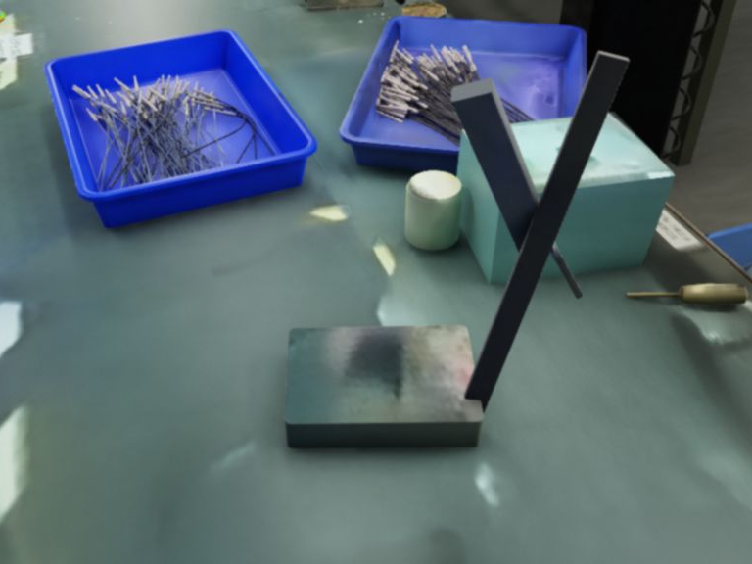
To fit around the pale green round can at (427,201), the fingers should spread 54 mm.
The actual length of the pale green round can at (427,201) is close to 81 mm.
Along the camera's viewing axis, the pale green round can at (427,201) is 849 mm out.
